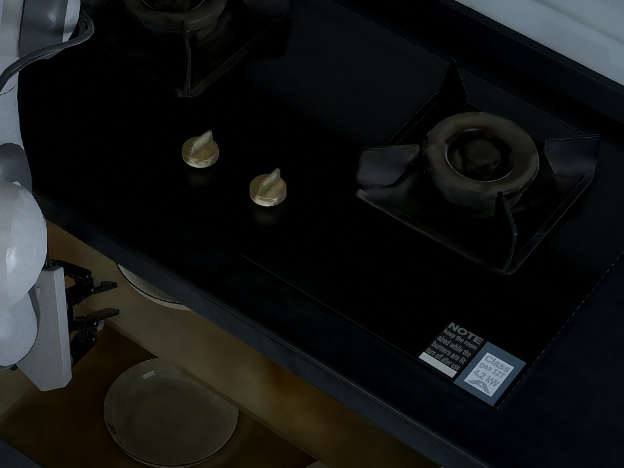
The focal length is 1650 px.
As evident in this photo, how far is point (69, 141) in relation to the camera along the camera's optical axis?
1853mm

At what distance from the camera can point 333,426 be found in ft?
6.460

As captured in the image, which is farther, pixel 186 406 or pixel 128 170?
pixel 186 406

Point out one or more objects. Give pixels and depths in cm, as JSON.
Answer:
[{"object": "burner grate", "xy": [390, 167], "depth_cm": 181.3}, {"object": "knob", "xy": [270, 187], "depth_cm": 180.6}]

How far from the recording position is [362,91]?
1.952 metres

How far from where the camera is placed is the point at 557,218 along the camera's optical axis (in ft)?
5.970

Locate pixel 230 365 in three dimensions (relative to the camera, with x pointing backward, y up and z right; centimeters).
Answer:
(-201.8, -16.1, -9.9)

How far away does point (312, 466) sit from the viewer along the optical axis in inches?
94.13

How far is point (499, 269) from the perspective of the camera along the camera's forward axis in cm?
175.9

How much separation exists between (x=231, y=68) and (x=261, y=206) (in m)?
0.226

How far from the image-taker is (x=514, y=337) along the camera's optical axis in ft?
5.623

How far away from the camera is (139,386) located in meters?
2.489

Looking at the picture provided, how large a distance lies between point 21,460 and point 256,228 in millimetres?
392

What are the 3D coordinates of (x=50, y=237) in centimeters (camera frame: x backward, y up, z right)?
(-213.4, -0.4, -33.8)

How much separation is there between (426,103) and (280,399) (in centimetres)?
39.6

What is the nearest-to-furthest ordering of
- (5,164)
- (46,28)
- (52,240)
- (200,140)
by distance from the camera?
(46,28)
(5,164)
(200,140)
(52,240)

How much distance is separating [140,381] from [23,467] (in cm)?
95.6
